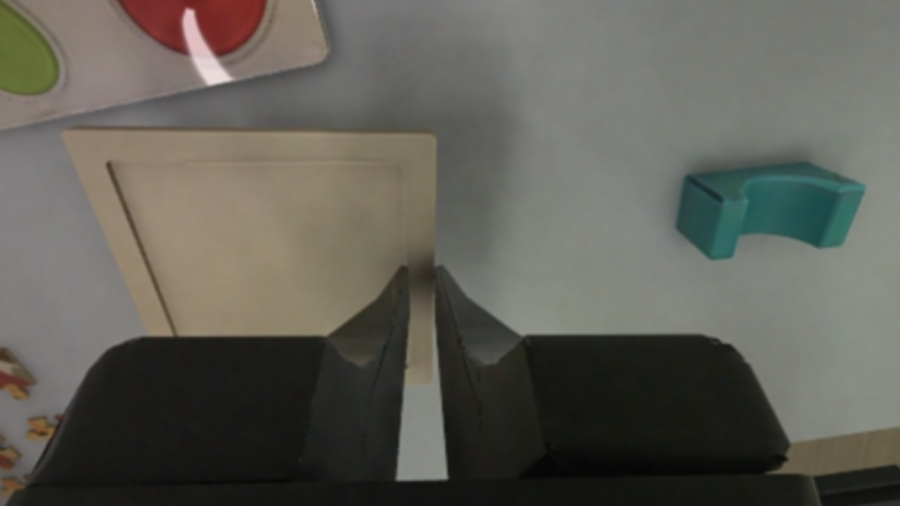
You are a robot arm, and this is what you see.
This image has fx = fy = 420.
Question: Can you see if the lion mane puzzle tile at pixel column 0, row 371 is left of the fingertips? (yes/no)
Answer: Yes

